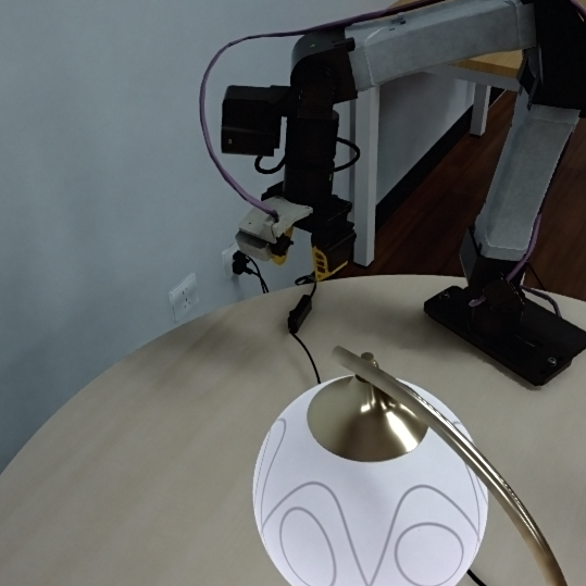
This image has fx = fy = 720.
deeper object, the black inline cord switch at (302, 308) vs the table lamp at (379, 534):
The black inline cord switch
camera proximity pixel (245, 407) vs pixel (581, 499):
Pixel (581, 499)
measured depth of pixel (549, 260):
238.8 centimeters
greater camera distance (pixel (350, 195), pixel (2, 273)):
Pixel (350, 195)
